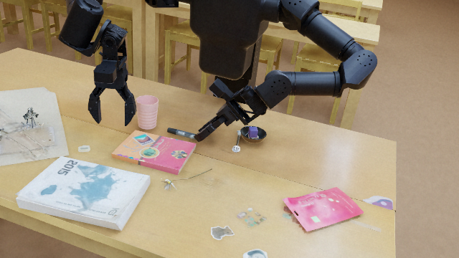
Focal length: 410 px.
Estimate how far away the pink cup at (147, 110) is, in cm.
148.3
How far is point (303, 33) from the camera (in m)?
1.348
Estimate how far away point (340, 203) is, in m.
1.192
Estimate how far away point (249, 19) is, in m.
1.376
